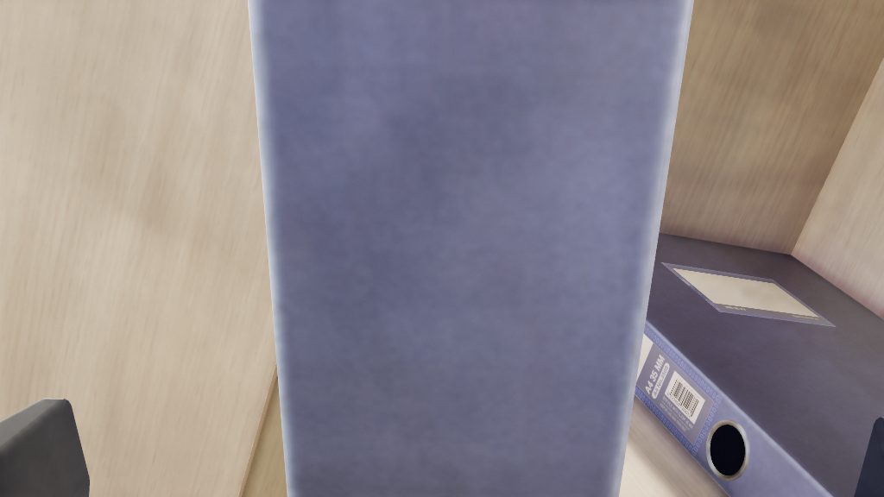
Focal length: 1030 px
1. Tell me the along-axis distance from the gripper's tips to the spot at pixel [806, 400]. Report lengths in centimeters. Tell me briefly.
The spot at pixel [806, 400]: 32.2 cm.
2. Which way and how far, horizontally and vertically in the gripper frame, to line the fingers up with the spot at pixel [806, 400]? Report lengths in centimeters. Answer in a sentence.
To center the spot at pixel [806, 400] on the tool axis, the gripper moves 16.7 cm to the right and 25.5 cm down.
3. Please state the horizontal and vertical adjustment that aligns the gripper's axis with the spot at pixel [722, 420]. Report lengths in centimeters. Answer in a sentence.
Move the gripper 11.8 cm to the right and 24.5 cm down.
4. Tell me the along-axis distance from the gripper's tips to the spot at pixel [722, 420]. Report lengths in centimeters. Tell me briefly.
The spot at pixel [722, 420]: 29.3 cm.
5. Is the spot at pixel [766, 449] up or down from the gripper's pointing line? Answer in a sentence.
To aim directly at the spot at pixel [766, 449], the end effector must shift, in its own frame, down.
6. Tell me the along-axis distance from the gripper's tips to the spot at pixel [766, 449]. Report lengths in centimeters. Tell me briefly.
The spot at pixel [766, 449]: 26.7 cm.
